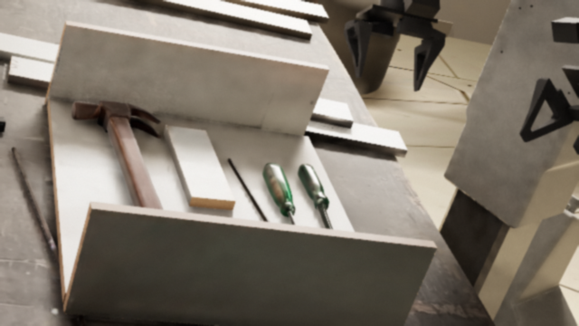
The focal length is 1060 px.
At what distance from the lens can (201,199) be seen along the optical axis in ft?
4.55

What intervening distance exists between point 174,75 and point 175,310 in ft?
1.59

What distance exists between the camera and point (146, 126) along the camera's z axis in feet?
5.00

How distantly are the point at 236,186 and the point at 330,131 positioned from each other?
29.0cm

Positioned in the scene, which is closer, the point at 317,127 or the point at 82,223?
the point at 82,223

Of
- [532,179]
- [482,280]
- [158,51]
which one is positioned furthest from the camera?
[482,280]

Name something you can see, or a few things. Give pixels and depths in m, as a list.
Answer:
- thin rod (49,235): 1.266 m
- long green screwdriver (313,183): 1.498 m
- long white strip (179,5): 1.975 m

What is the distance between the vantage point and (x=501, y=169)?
5.673 ft

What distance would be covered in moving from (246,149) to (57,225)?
37.7 centimetres

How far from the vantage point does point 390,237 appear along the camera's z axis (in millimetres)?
1220

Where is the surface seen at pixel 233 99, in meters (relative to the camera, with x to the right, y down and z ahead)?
(-0.085, -0.097, 1.611)

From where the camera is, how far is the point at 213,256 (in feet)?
3.81

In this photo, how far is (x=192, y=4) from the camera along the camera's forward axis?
198.8 centimetres

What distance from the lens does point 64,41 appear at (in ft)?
4.91

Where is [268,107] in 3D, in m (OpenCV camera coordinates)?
(-0.033, -0.086, 1.633)

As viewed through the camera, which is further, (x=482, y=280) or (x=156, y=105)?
(x=482, y=280)

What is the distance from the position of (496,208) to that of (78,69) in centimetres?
71.5

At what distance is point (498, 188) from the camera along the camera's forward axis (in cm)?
174.0
